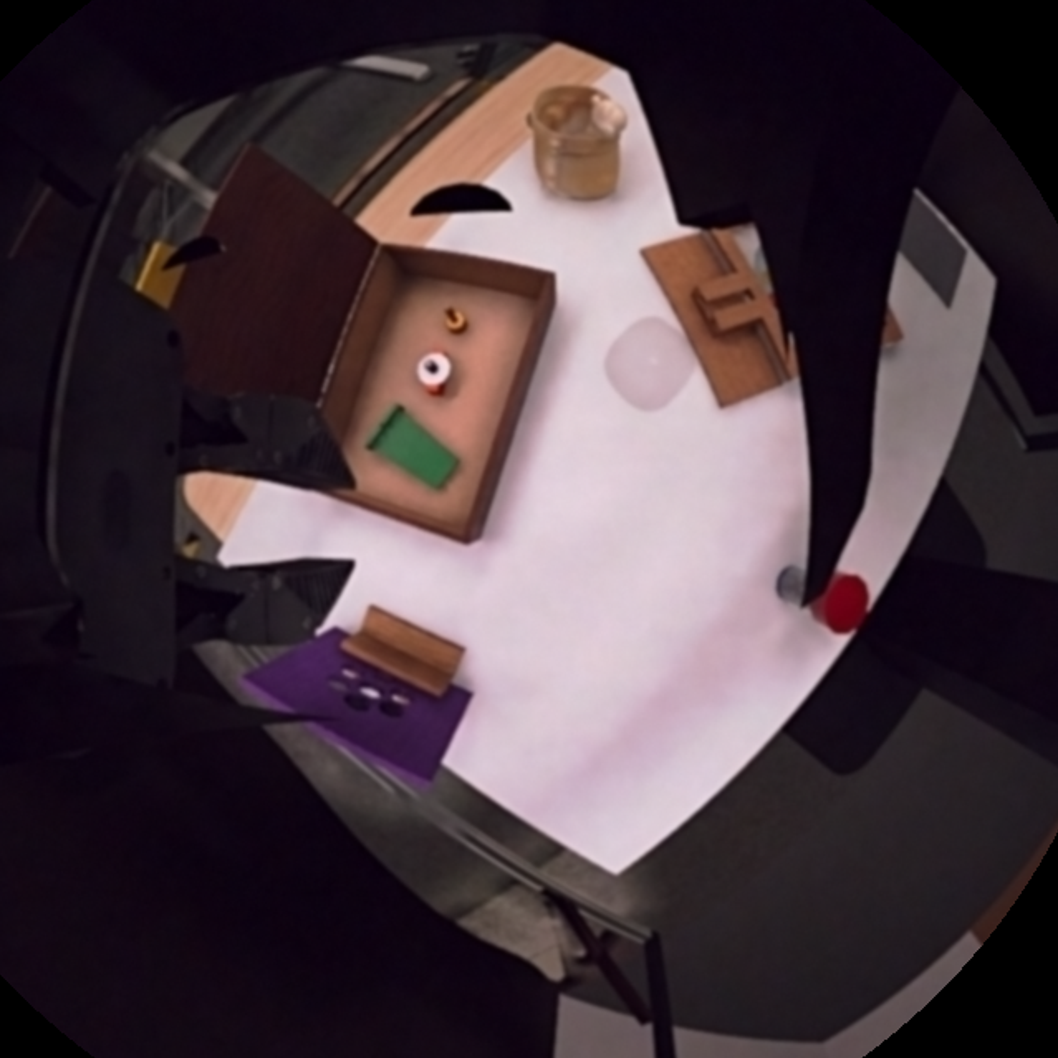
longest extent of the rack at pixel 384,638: 83mm
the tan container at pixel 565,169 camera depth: 271mm
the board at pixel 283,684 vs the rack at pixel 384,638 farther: The rack
